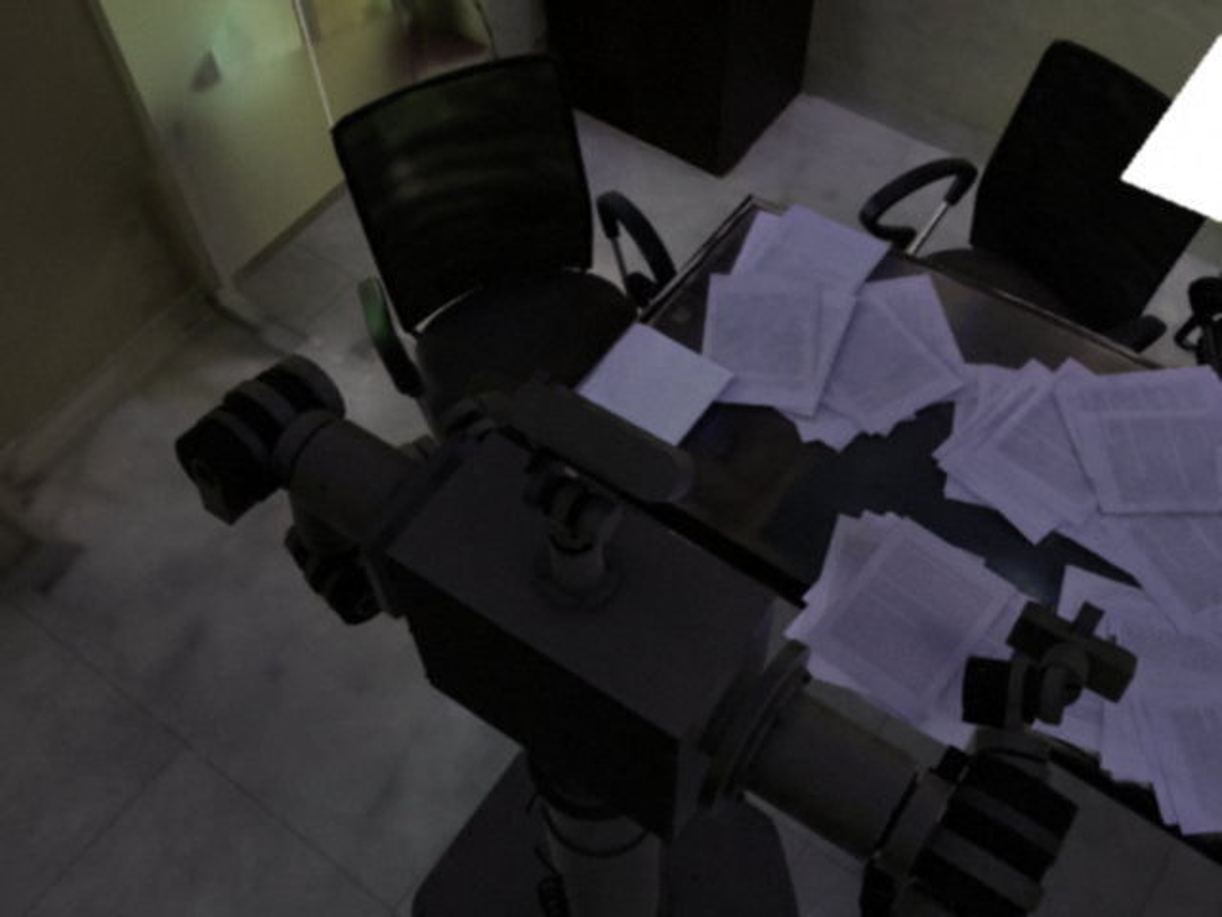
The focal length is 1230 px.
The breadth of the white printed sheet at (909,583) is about 0.2 m.
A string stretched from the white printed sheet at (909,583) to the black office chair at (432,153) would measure 1.3 m.
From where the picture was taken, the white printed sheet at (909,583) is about 2.0 m away.
